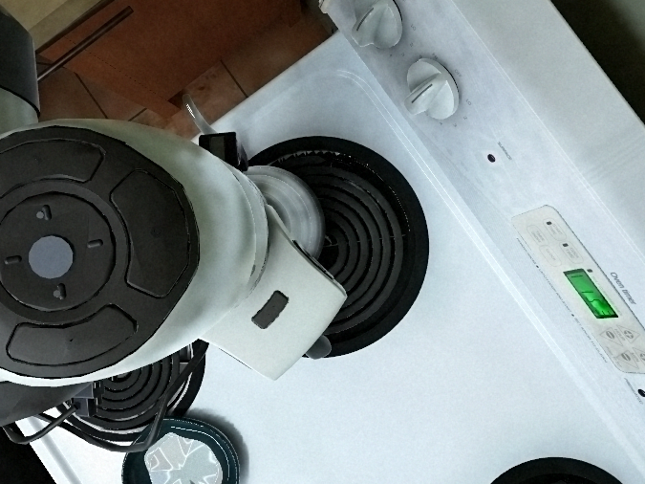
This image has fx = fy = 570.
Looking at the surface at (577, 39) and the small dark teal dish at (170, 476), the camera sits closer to the surface at (577, 39).
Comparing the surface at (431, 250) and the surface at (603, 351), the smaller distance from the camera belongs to the surface at (603, 351).
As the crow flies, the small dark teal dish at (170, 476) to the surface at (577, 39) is fifty-nine centimetres.
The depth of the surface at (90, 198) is fifteen centimetres.
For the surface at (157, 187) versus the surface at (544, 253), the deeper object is the surface at (544, 253).
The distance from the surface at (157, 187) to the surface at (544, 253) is thirty-nine centimetres.
